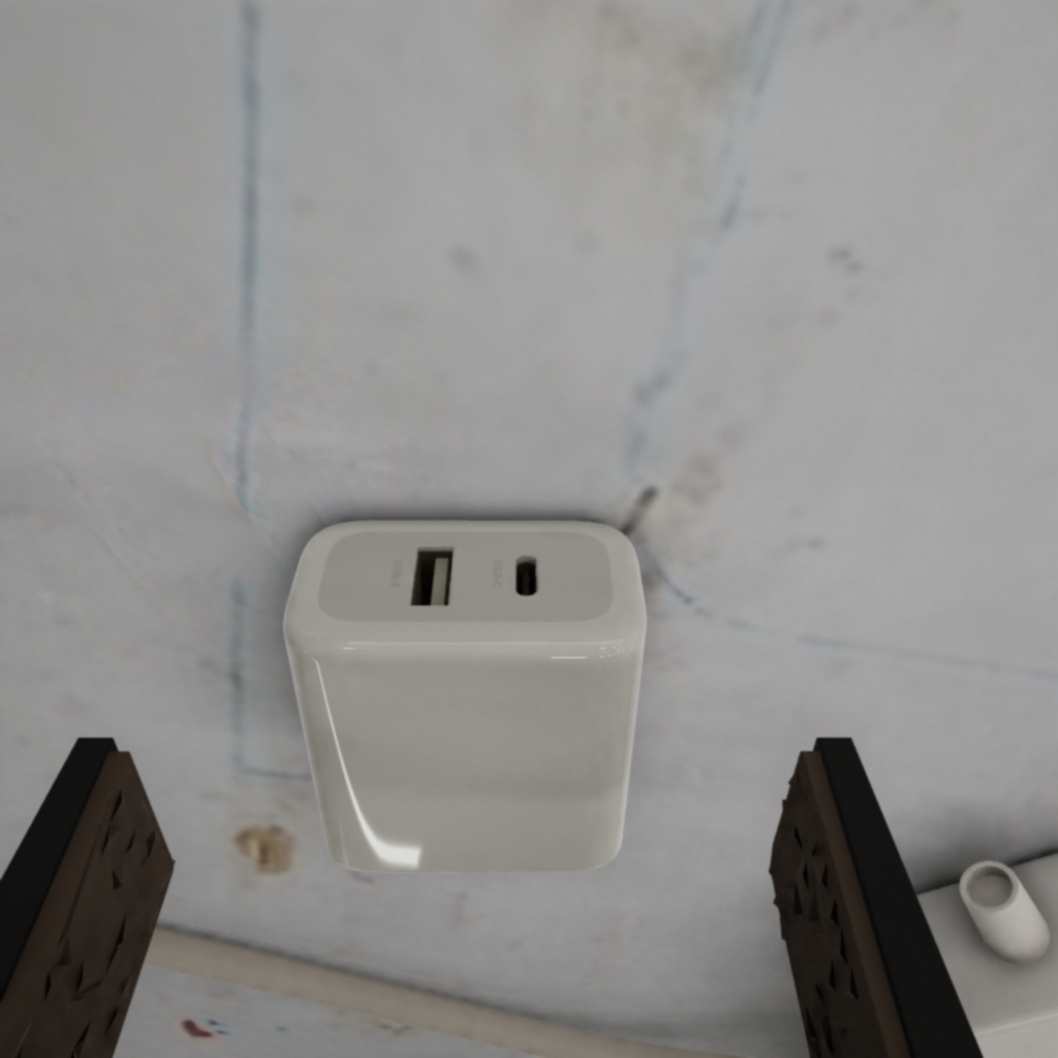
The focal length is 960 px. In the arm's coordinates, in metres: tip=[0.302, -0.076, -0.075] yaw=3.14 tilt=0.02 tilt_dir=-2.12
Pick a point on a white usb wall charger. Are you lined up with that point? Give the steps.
White usb wall charger: pixel (421, 752)
Spot straight below the gripper: (471, 746)
Gap right in the image ~ -0.007 m
Gap up in the image ~ -0.001 m
Image right, in the arm's axes = (cos(yaw), sin(yaw)) = (cos(3.14), sin(3.14)) = (-1.000, 0.002)
Image up, in the arm's axes = (-sin(yaw), cos(yaw)) = (-0.002, -1.000)
Move = gap right * image right + gap up * image up = -0.007 * (-1.000, 0.002) + (-0.001) * (-0.002, -1.000) = (0.007, 0.001) m
Target = tip + move = (0.302, -0.076) + (0.007, 0.001) = (0.309, -0.075) m
Length of the move = sqrt(0.007**2 + 0.001**2) = 0.007 m
Lined up (within 0.02 m)? 0.007 < 0.02, so yes
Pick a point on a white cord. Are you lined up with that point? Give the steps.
White cord: pixel (409, 1013)
Spot straight below the gripper: (471, 746)
Gap right in the image ~ -0.020 m
Gap up in the image ~ -0.116 m
Image right, in the arm's axes = (cos(yaw), sin(yaw)) = (cos(3.14), sin(3.14)) = (-1.000, 0.002)
Image up, in the arm's axes = (-sin(yaw), cos(yaw)) = (-0.002, -1.000)
Move = gap right * image right + gap up * image up = -0.020 * (-1.000, 0.002) + (-0.116) * (-0.002, -1.000) = (0.020, 0.116) m
Target = tip + move = (0.302, -0.076) + (0.020, 0.116) = (0.322, 0.040) m
Length of the move = sqrt(0.020**2 + 0.116**2) = 0.118 m
Lined up (within 0.02 m)? 0.118 >= 0.02, so no
